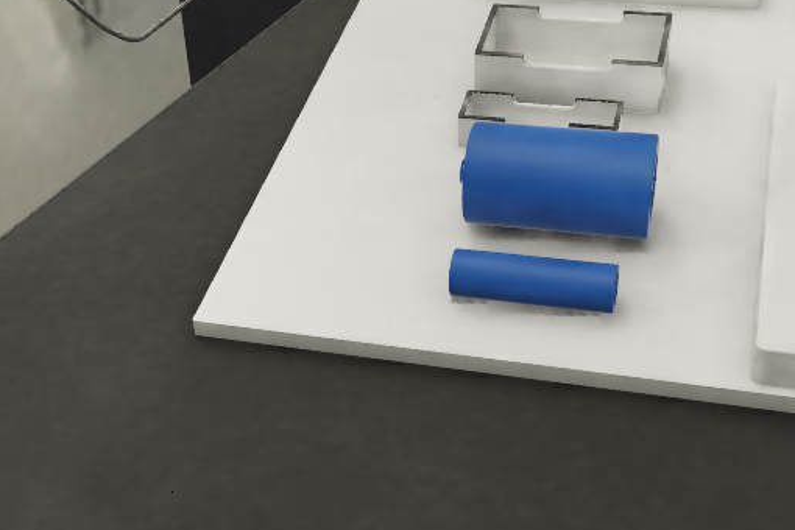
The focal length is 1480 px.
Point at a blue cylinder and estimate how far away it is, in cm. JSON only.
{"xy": [568, 275], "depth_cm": 44.2}
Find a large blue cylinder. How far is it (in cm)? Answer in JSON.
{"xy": [580, 172], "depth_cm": 45.8}
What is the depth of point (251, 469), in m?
0.420
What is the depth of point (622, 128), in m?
0.526
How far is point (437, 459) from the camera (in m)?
0.416
